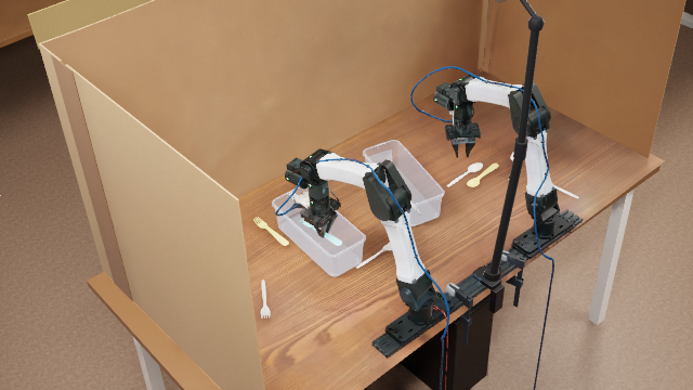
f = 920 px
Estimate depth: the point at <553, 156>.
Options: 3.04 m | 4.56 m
3.04 m
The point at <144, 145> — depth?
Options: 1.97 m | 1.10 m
1.97 m
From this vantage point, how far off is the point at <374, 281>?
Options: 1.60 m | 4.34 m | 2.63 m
2.63 m
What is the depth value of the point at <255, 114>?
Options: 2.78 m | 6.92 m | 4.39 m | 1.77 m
2.78 m
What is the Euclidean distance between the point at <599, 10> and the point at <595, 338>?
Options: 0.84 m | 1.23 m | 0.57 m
1.23 m
